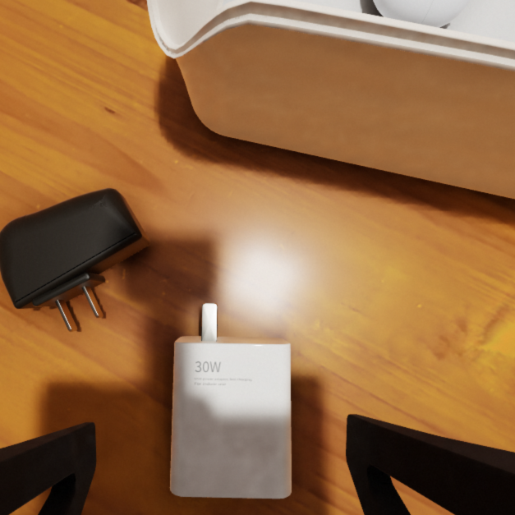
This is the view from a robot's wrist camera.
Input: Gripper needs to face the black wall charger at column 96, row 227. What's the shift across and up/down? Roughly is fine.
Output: 5 cm to the left, 6 cm up
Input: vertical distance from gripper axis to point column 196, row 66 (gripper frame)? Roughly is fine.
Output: 12 cm up
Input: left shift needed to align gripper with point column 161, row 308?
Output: yes
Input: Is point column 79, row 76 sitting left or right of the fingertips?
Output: left
